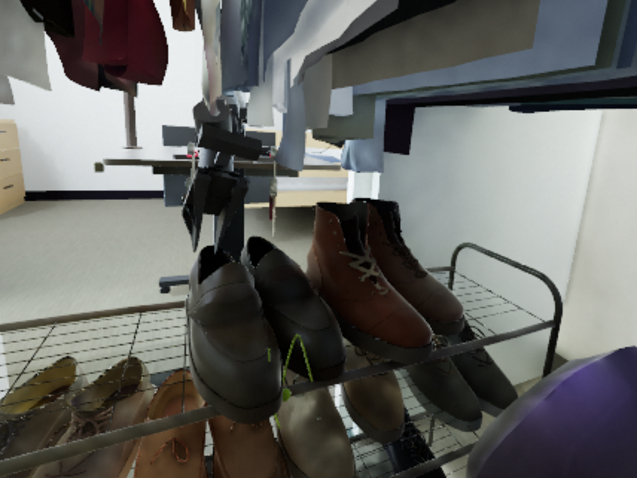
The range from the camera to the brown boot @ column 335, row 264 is 56 centimeters.
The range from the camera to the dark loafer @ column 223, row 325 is 45 centimeters.
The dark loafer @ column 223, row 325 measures 11 centimeters across.
